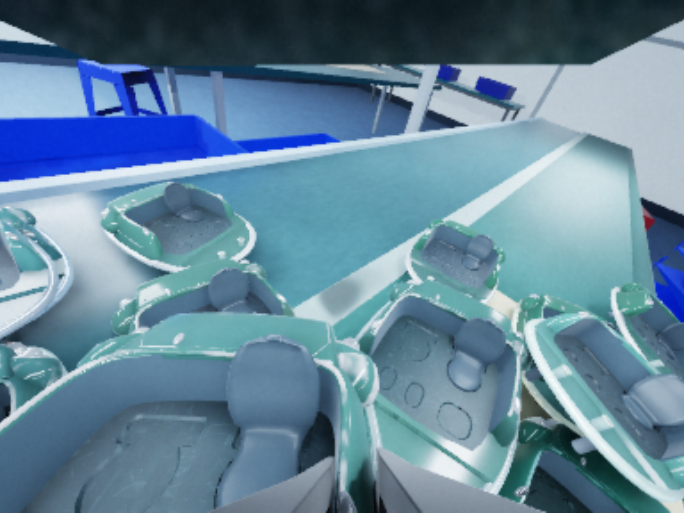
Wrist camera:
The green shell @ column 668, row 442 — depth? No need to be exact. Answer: The green shell @ column 668, row 442 sits about 8 inches away.
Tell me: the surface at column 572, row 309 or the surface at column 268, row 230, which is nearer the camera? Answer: The surface at column 572, row 309 sits closer.
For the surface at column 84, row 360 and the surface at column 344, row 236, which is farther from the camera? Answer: I'd go with the surface at column 344, row 236.
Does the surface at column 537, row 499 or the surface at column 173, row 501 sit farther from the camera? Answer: That's the surface at column 537, row 499.
